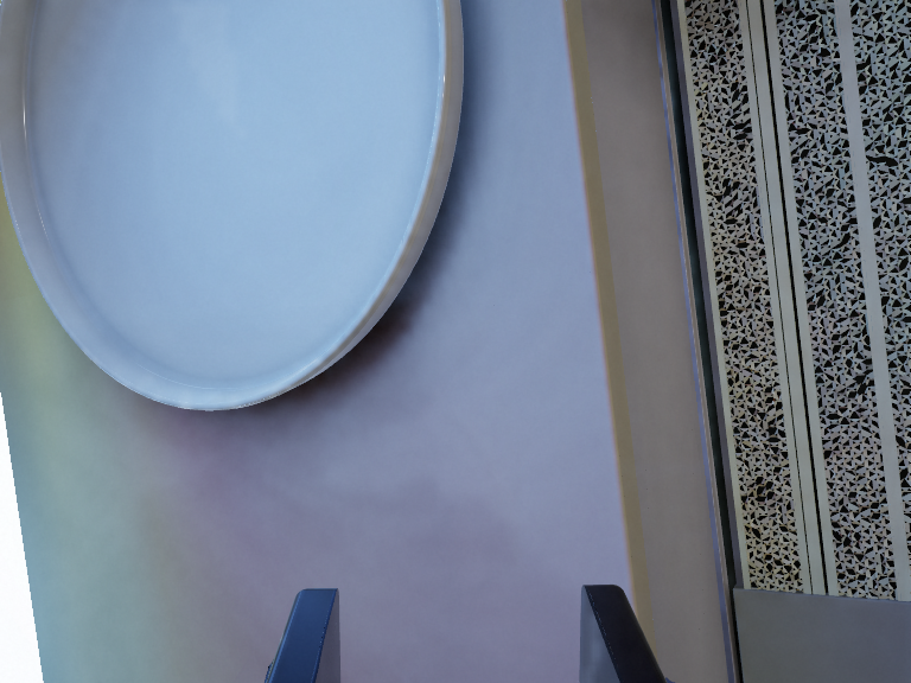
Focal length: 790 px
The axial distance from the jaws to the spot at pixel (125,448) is twenty-six centimetres.
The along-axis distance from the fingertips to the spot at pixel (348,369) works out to eighteen centimetres.
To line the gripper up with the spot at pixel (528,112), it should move two centimetres to the right and eleven centimetres up.
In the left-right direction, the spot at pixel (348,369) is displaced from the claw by four centimetres to the left.
